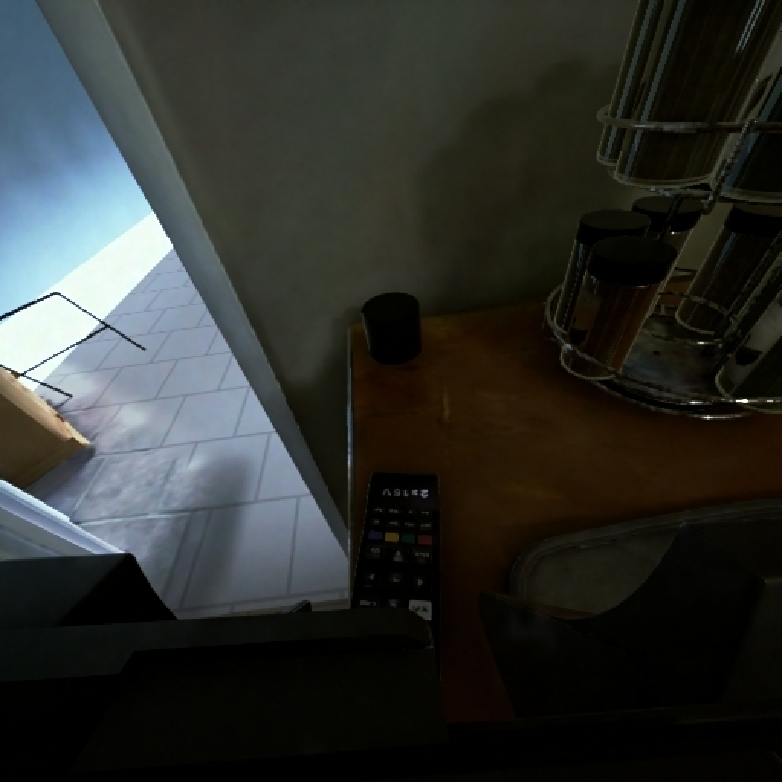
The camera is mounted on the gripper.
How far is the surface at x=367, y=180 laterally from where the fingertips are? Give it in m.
Left: 0.011 m

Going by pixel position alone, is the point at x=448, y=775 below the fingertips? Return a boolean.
True

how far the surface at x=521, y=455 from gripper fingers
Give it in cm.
13.8 cm

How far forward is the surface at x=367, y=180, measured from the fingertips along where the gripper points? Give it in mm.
242 mm

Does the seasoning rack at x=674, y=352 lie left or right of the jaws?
Right

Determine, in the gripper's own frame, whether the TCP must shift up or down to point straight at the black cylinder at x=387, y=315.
Up

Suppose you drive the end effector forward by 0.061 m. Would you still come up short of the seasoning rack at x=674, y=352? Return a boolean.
True

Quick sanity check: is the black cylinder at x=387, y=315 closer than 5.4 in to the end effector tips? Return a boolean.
False

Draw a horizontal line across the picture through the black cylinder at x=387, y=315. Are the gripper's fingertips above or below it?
Below

